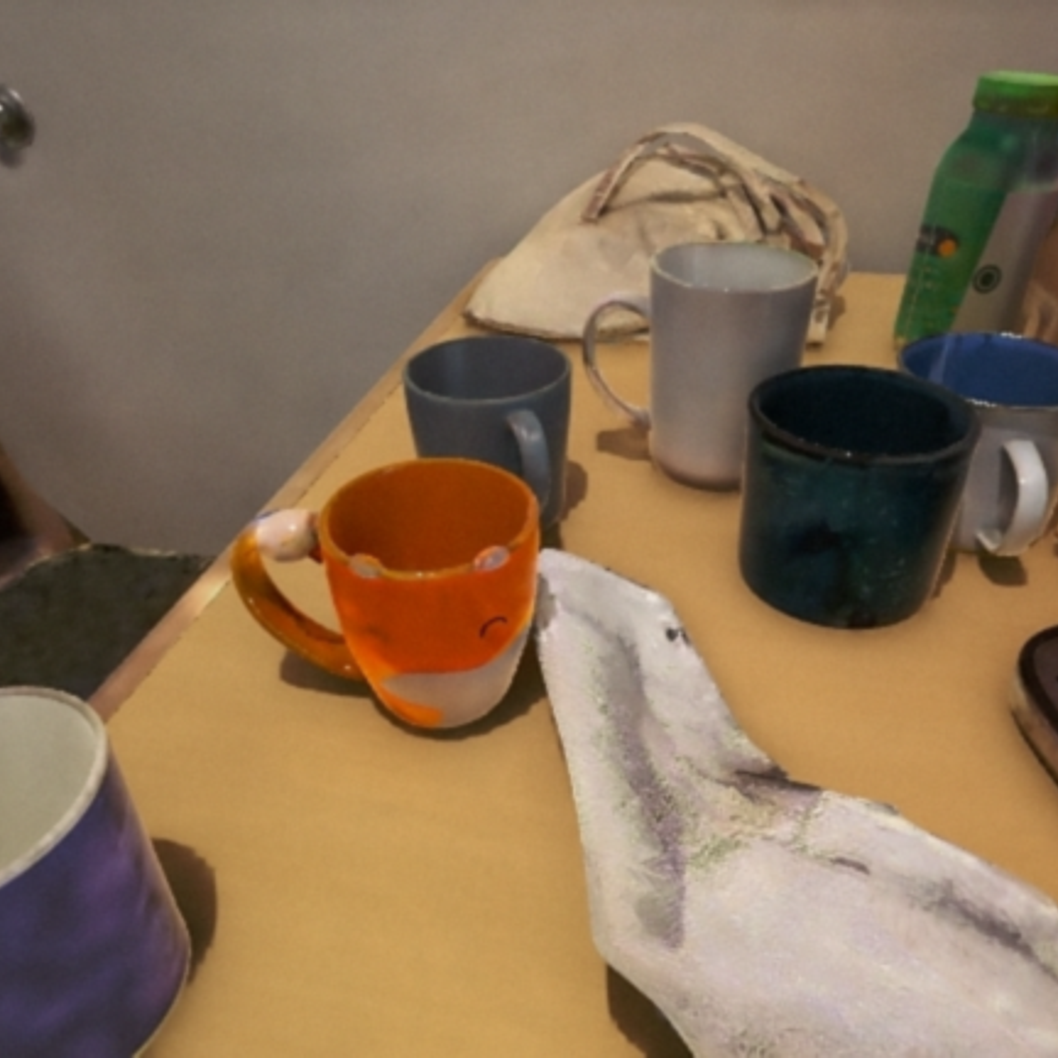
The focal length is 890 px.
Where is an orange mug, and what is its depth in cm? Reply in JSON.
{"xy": [429, 557], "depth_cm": 40.1}
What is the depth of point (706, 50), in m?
0.786
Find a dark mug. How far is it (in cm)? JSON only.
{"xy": [824, 466], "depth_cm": 37.7}
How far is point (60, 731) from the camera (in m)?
0.268
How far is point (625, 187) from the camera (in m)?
0.735
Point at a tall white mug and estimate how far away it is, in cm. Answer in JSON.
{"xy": [765, 304], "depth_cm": 45.6}
